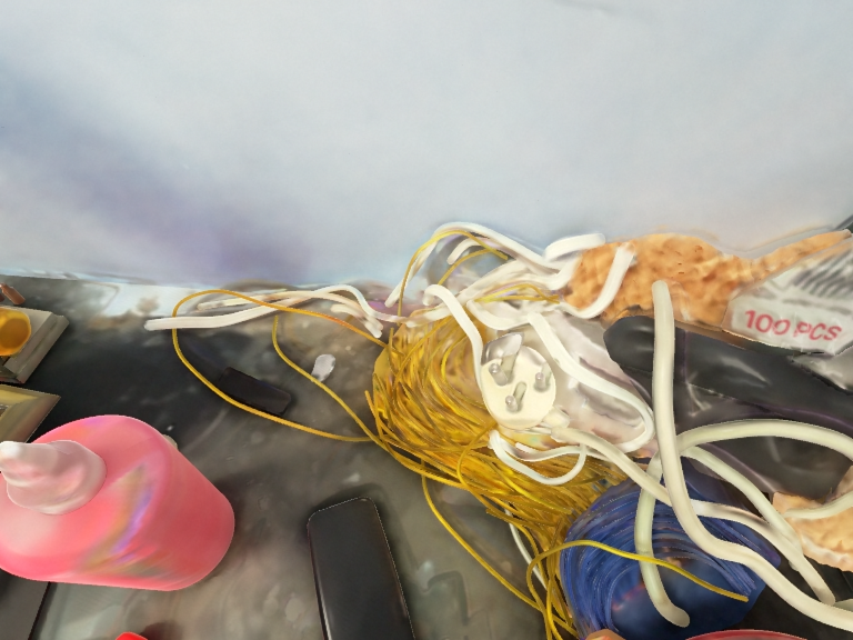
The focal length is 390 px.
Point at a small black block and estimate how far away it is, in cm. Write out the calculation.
Position in the image: (262, 395)
Opposite edges: (220, 377), (287, 407)
Size in pixels = sqrt((287 - 220)**2 + (407 - 377)**2) = 73 px
True size ~ 5.4 cm
Distance = focal length * true size / size in pixels = 390 * 5.4 / 73 = 28.8 cm
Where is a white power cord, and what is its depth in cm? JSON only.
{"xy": [529, 402], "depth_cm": 24.0}
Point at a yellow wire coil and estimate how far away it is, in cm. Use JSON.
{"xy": [441, 357], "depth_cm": 29.0}
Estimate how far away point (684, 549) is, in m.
0.236
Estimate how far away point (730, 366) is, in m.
0.228
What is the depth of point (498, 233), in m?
0.288
